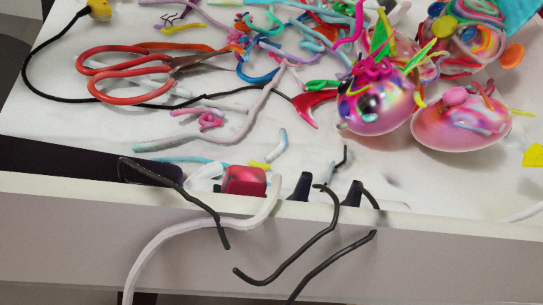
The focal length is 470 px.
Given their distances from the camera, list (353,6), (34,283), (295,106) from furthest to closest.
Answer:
1. (353,6)
2. (295,106)
3. (34,283)

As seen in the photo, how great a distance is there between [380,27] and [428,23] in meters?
0.140

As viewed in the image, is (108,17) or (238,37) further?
(238,37)

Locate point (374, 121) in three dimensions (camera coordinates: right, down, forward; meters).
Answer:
(0.097, -0.029, 0.441)

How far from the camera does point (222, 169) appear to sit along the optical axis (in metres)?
0.401

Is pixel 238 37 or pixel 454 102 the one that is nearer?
pixel 454 102

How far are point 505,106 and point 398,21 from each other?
266 mm

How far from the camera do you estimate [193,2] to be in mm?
574

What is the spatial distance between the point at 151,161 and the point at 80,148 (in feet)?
0.186

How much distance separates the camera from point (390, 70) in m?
0.437

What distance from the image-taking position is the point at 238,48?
1.660 feet

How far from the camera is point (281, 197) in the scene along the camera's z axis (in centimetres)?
36.9

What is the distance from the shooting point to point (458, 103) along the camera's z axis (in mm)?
453

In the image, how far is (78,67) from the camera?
1.410 ft

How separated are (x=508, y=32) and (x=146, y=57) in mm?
425

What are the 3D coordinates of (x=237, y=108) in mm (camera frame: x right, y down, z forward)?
(-34, -44, 466)

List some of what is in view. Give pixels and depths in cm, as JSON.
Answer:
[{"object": "pale cable", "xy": [192, 225], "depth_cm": 26.5}, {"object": "yellow bent cord", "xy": [171, 30], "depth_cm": 52.6}, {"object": "pink egg-shaped craft", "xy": [465, 116], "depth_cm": 44.5}, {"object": "red flared ornament", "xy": [308, 99], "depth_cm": 50.1}, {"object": "turquoise pipe cleaner", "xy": [260, 30], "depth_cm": 55.0}, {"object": "long pale pipe cleaner", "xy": [155, 145], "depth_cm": 40.3}]

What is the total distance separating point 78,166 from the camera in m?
0.366
